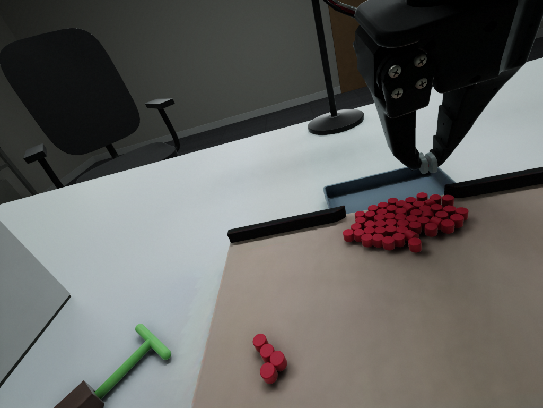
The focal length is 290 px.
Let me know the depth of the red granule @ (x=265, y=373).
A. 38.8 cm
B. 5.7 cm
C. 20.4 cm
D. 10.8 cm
D.
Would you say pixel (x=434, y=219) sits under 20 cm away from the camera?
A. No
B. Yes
B.
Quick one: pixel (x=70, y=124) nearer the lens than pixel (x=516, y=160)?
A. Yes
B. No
B.
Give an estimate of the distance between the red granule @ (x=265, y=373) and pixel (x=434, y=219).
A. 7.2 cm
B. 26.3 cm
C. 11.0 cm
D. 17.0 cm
C.
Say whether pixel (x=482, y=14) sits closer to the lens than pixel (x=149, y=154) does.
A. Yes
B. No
A.
